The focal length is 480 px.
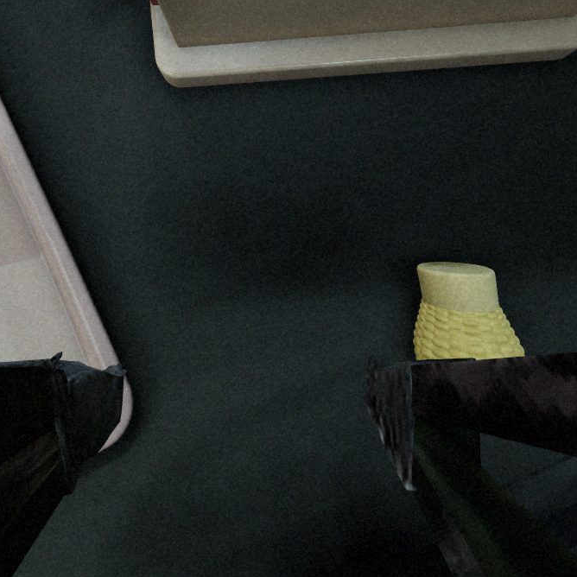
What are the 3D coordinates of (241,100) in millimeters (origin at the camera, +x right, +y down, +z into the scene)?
(-17, -67, 169)

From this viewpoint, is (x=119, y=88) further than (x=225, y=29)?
Yes

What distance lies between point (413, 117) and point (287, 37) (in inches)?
2.07

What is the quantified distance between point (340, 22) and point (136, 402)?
147 millimetres

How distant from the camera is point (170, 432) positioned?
0.18 metres

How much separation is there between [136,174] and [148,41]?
0.05 meters

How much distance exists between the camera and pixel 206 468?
178 mm

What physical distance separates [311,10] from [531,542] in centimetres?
13.9

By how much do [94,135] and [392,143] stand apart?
0.11 meters

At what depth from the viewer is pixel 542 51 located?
16.2 centimetres

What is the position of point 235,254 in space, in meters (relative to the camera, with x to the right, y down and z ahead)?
(-0.020, -0.013, 0.173)

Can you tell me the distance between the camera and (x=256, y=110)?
169mm

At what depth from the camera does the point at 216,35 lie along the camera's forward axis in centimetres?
14.9

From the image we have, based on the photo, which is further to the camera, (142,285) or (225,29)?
(142,285)

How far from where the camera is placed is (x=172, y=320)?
173mm

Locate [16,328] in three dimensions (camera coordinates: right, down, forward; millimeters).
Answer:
(-98, 14, 168)

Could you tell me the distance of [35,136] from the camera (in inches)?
6.57

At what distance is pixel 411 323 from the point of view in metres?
0.18

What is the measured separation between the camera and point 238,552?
180mm

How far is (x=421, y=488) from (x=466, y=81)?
14.5cm
